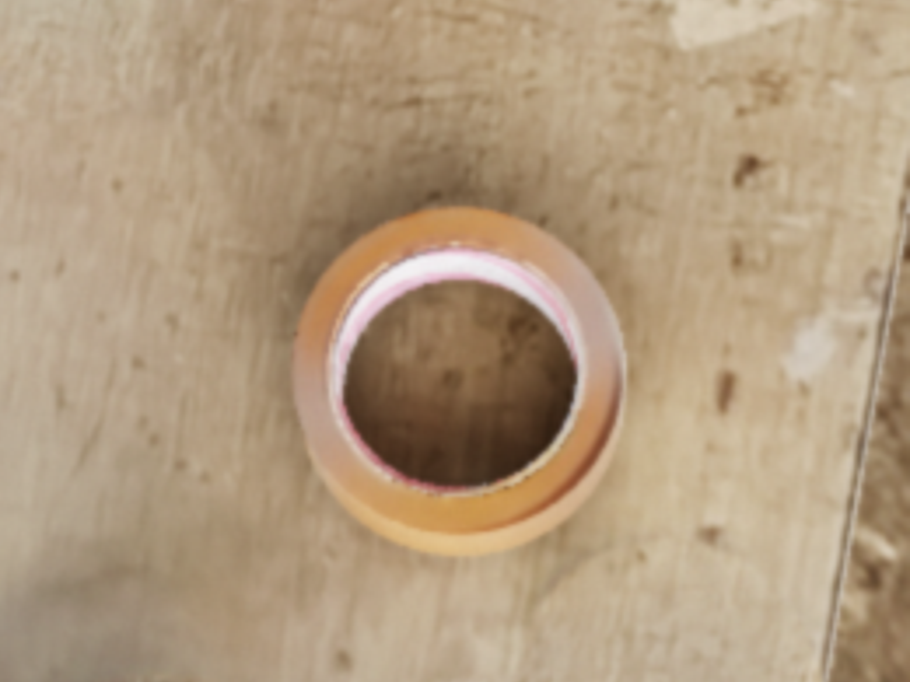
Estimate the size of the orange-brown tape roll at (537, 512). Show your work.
Real size ≈ 11.0 cm
Opposite edges: (458, 207), (458, 556)
Size in the image = 556 - 207 = 349 px
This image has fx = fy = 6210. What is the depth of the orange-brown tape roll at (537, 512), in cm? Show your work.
Depth = focal length · real size / size in the image = 6210 · 11.0 / 349 = 195.7 cm
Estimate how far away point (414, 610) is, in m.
1.968
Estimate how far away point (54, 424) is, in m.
1.994
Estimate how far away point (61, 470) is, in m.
1.990
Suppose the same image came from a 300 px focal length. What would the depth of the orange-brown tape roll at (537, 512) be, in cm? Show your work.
Depth = focal length · real size / size in the image = 300 · 11.0 / 349 = 9.5 cm
